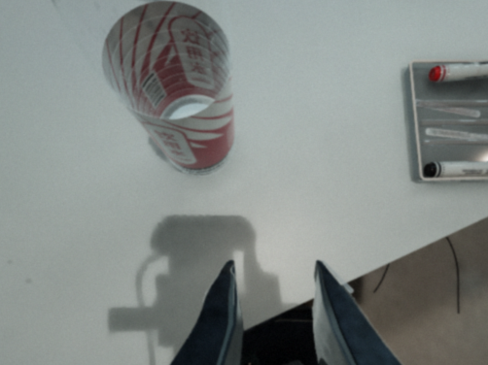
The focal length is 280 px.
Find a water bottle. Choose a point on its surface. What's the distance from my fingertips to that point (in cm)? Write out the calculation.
Where the fingertips would meet: at (278, 274), depth ~ 9.9 cm
Water bottle: at (150, 27), depth ~ 8.6 cm
Ahead = object depth - fingertip depth = 8.6 - 9.9 = -1.3 cm
Right of the fingertips ~ -4.0 cm
Down from the fingertips ~ -7.9 cm
Straight-line distance = sqrt(ahead**2 + right**2 + down**2) = sqrt((-1.3)**2 + (-4.0)**2 + (-7.9)**2) = 8.9 cm
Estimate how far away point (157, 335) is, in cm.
24.5
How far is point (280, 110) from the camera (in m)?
0.276
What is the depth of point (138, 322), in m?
0.245
